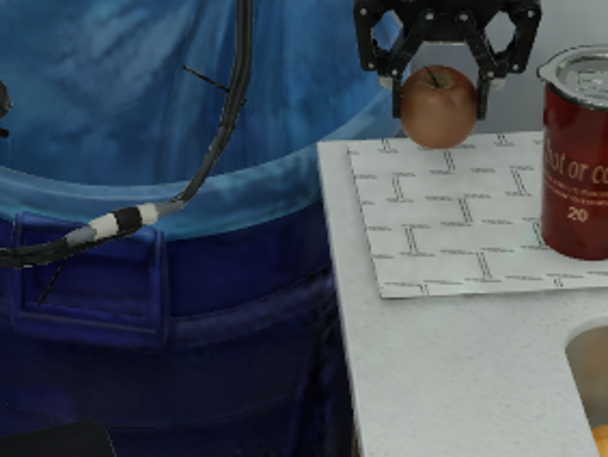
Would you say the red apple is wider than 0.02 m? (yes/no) Yes.
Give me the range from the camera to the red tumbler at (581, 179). 1.066 m.
